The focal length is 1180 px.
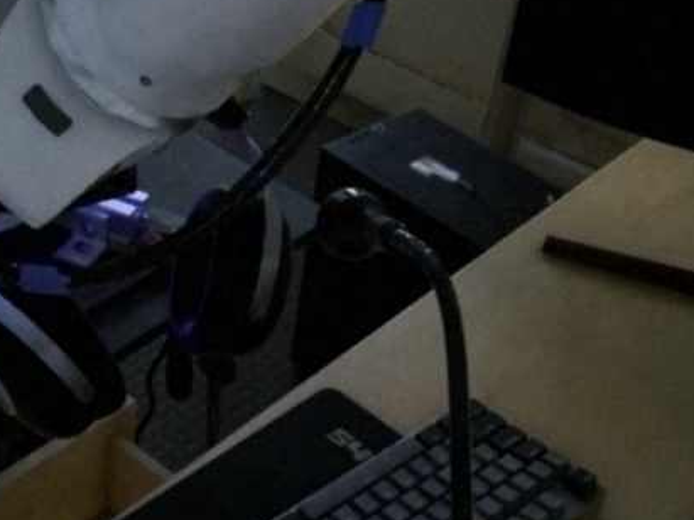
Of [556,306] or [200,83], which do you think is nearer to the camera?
[200,83]

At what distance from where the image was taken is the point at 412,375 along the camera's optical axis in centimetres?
96.5

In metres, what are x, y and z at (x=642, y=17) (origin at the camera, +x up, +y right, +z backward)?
(0.202, 0.247, -1.002)

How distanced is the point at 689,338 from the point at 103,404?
59.6cm

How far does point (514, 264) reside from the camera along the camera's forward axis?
3.651 feet

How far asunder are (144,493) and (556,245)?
45.1 centimetres

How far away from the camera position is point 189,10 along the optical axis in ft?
1.330

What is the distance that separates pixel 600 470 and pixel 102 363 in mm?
435

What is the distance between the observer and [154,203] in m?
1.159

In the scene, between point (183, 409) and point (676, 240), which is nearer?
point (676, 240)

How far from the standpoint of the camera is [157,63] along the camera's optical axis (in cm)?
43.7

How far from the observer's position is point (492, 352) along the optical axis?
1.004 metres

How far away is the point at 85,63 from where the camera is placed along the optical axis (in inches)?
17.64

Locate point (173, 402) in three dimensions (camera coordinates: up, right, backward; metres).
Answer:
(-0.242, -0.295, -1.981)

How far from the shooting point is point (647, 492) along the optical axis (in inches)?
35.24

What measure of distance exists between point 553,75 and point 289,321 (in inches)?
46.40

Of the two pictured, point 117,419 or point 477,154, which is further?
point 477,154
